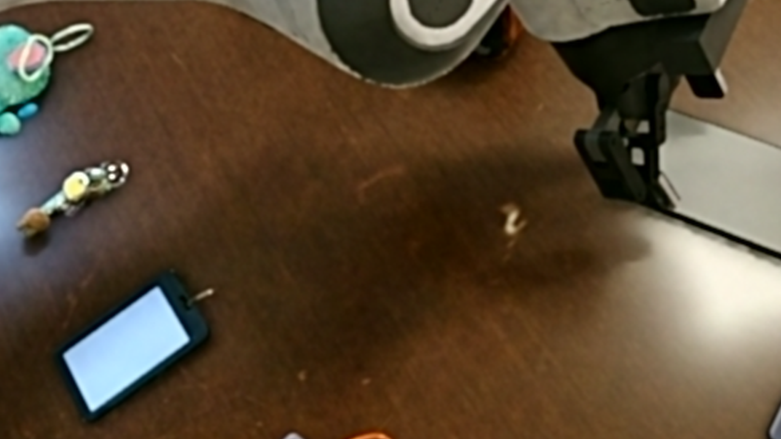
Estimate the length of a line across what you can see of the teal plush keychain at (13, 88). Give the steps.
Physical span ~ 8.5 cm
Edge pixels: (4, 27), (19, 129)
Span in the image = sqrt((19 - 4)**2 + (129 - 27)**2) = 103 px
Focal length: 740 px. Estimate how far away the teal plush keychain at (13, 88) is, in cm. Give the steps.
Distance = focal length * physical span / span in the image = 740 * 8.5 / 103 = 61.1 cm
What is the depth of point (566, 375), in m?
0.512
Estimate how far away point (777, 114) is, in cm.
55.7
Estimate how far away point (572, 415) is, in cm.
50.2
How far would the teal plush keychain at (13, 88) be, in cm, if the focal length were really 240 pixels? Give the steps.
Distance = focal length * physical span / span in the image = 240 * 8.5 / 103 = 19.8 cm
